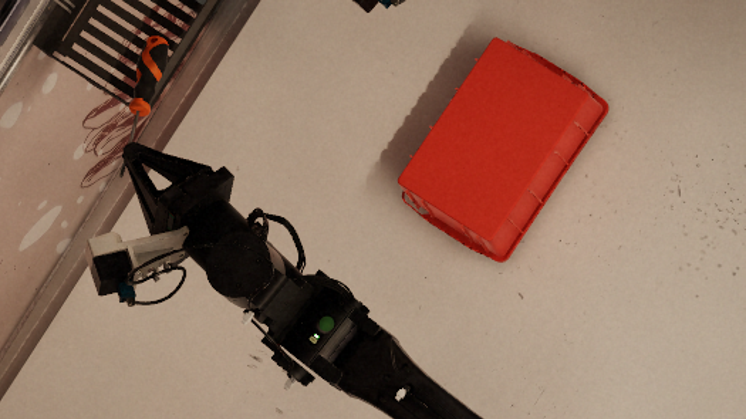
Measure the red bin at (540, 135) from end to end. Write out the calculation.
Actual size ≈ 20.4 cm
Opposite edges: (443, 232), (555, 65)
Apparent size = √((555 - 443)² + (232 - 65)²) = 201 px
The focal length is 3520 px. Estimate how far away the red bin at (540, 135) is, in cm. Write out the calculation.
Depth = focal length × actual size / apparent size = 3520 × 20.4 / 201 = 357.3 cm
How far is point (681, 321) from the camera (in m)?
3.484
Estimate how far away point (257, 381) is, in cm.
360.4
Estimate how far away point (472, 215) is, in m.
3.504
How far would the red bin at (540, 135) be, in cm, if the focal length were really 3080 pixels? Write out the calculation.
Depth = focal length × actual size / apparent size = 3080 × 20.4 / 201 = 312.6 cm
